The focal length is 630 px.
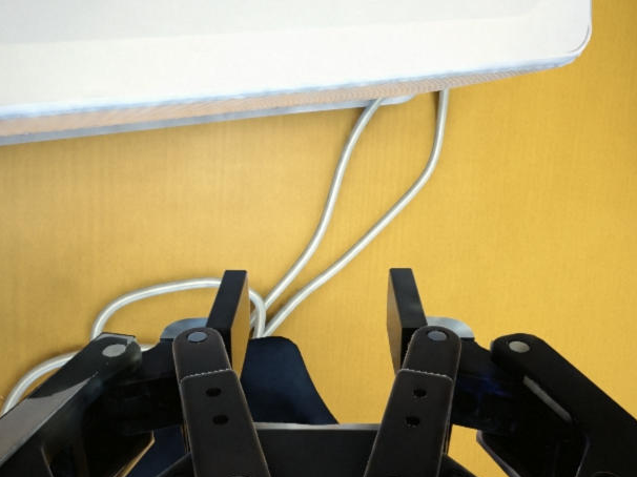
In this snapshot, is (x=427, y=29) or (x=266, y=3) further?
(x=427, y=29)

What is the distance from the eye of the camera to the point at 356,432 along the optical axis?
127 millimetres

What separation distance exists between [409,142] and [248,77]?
23.2 centimetres

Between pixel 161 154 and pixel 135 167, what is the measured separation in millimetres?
17

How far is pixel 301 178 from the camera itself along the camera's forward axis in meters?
0.414

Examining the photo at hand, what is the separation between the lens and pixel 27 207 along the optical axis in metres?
0.353

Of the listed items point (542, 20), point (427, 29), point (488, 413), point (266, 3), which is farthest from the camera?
point (542, 20)

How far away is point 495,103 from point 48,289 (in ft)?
1.087

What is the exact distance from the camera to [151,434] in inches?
6.23

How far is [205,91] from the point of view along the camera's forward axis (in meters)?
0.222

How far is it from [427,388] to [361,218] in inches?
12.23

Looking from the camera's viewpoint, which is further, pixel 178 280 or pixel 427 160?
pixel 427 160

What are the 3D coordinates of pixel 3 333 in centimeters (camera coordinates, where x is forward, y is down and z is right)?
(35.7, 5.4, -17.9)

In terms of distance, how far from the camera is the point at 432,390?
12.7cm

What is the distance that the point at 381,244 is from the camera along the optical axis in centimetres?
44.5

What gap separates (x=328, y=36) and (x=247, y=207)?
0.181 metres

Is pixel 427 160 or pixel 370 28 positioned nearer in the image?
pixel 370 28

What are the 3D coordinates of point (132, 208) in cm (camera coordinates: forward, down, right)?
(37.5, -1.8, -11.1)

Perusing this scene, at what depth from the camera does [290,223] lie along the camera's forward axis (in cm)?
41.6

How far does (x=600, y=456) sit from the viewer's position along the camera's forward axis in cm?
11.5

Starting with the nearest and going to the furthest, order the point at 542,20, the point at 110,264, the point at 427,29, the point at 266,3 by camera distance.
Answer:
1. the point at 266,3
2. the point at 427,29
3. the point at 542,20
4. the point at 110,264

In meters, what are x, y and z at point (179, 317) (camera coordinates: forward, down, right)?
(0.396, 0.050, -0.088)

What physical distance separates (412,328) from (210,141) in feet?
0.840
